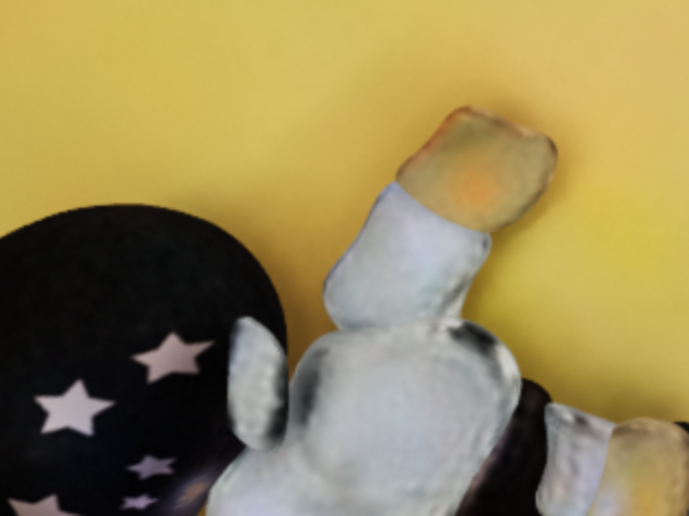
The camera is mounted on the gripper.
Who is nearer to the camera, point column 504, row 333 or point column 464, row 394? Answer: Point column 464, row 394, it seems.
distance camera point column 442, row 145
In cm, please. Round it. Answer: Somewhere near 27cm.
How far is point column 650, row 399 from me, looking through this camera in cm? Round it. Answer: 30cm, roughly.
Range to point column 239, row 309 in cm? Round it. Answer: 26cm or so.
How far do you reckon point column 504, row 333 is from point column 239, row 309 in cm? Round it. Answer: 8cm or so.
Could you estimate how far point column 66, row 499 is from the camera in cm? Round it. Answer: It's roughly 24cm from the lens.
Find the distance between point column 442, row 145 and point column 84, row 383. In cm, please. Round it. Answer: Just about 10cm.
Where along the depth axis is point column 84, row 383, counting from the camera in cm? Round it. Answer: Roughly 23cm from the viewpoint.
